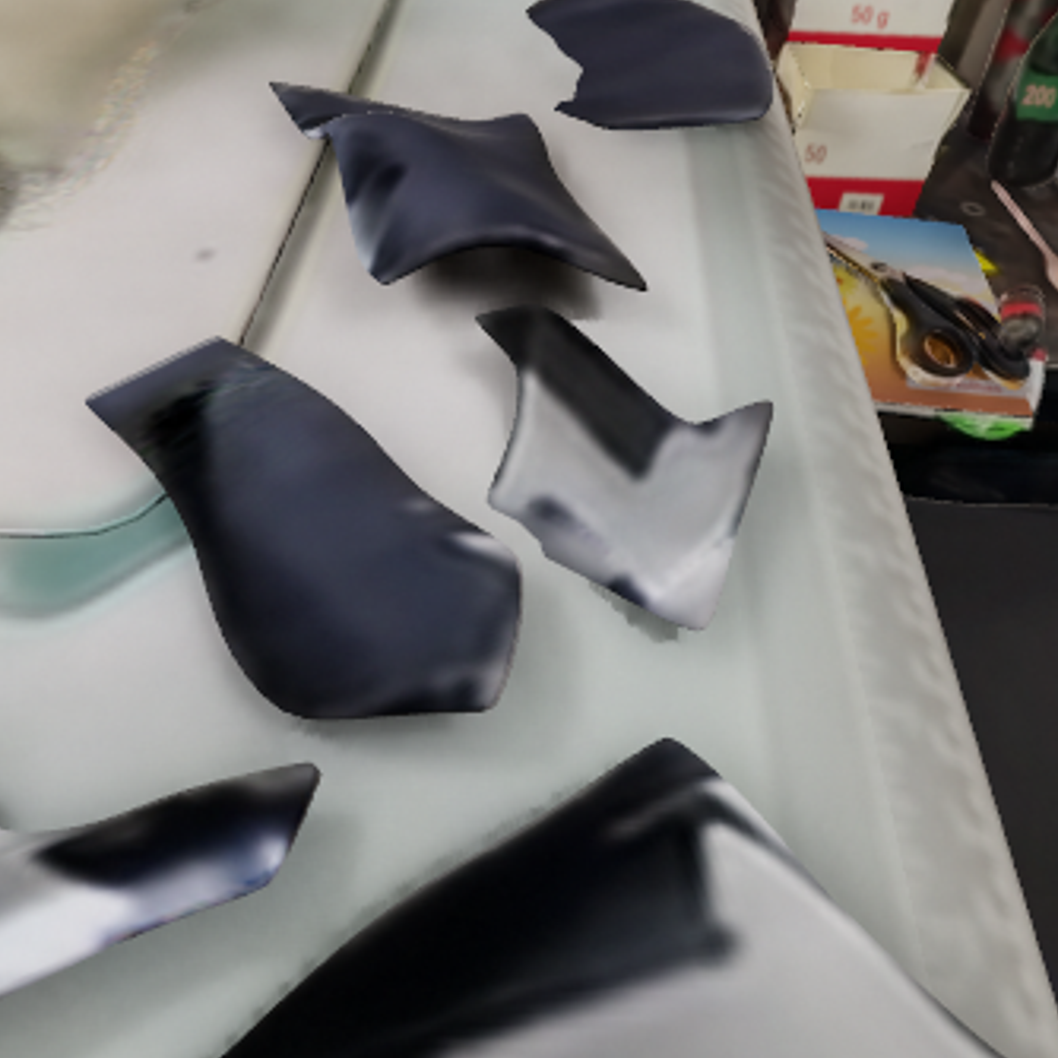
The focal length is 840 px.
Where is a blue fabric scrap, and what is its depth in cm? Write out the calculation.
Pixel: (353, 543)
Edge pixels: (221, 634), (379, 445)
Span in pixels = √((379 − 221)² + (634 − 445)²) = 246 px
Actual span ≈ 3.2 cm
Distance from the camera = focal length × actual span ÷ span in pixels = 840 × 3.2 ÷ 246 = 10.9 cm
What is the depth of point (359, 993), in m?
0.078
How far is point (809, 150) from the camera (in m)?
0.589
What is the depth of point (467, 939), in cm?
7.8
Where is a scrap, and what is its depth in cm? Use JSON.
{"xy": [581, 464], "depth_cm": 12.6}
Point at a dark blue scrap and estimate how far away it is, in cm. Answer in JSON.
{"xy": [413, 159], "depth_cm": 14.8}
